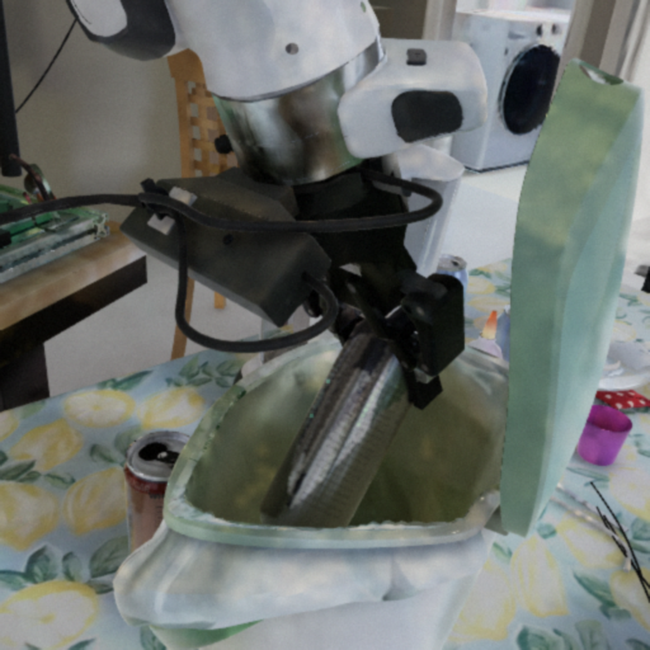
- the point at (532,646) vs the point at (348,234) farther: point at (532,646)
- depth at the point at (512,465) (mm): 289
- measured depth of the point at (318,207) (mm): 352
- the point at (363,622) depth (from camera) (mm): 389
- estimated 3D distance, the point at (348,234) to the point at (363,622) (mm): 213
